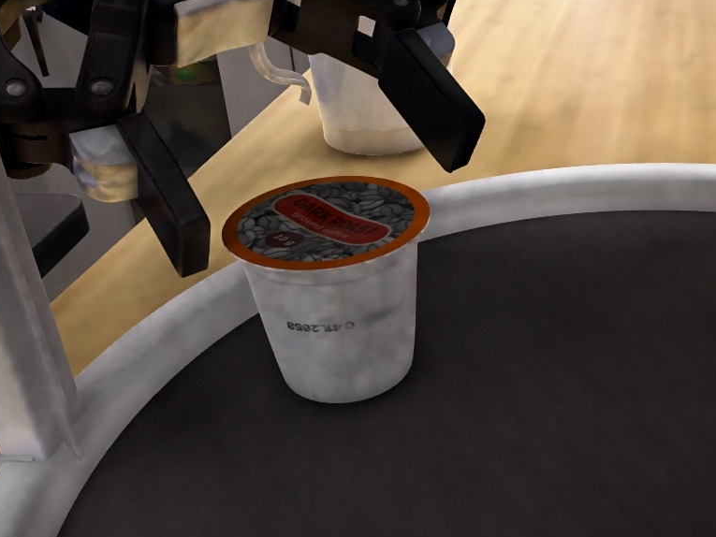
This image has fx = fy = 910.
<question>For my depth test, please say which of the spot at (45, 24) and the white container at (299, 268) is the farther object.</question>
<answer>the spot at (45, 24)</answer>
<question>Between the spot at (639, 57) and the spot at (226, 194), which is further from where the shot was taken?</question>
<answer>the spot at (639, 57)</answer>
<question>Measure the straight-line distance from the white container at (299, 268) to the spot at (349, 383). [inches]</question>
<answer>1.5 in</answer>
